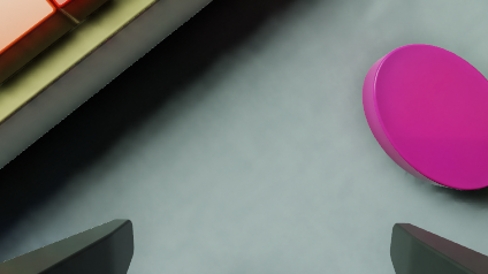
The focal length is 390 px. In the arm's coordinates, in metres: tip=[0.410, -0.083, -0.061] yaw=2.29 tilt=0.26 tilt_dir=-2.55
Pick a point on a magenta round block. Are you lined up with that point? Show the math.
Magenta round block: pixel (427, 86)
Going straight down, the gripper lands at: (260, 217)
Gap right in the image ~ 0.055 m
Gap up in the image ~ 0.048 m
Image right, in the arm's axes = (cos(yaw), sin(yaw)) = (cos(2.29), sin(2.29)) = (-0.659, 0.752)
Image up, in the arm's axes = (-sin(yaw), cos(yaw)) = (-0.752, -0.659)
Move = gap right * image right + gap up * image up = 0.055 * (-0.659, 0.752) + 0.048 * (-0.752, -0.659) = (-0.072, 0.010) m
New position = tip + move = (0.410, -0.083) + (-0.072, 0.010) = (0.338, -0.073) m
Distance to move = sqrt((-0.072)**2 + 0.010**2) = 0.073 m
Lined up (within 0.02 m)? 0.073 >= 0.02, so no
